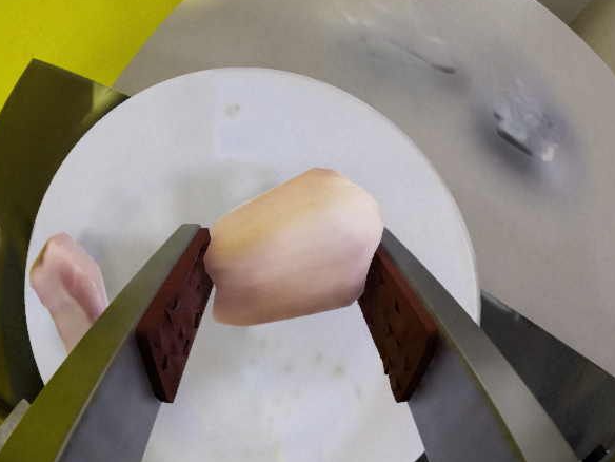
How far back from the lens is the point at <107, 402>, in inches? Around 0.9 in.
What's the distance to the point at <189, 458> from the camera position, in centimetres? Around 12.1 cm.
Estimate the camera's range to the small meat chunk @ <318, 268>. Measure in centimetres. Around 5.5 cm.
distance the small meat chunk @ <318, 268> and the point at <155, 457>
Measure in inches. Around 6.5 in.
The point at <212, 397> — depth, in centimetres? Around 13.1 cm.
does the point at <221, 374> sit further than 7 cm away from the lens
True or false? True.
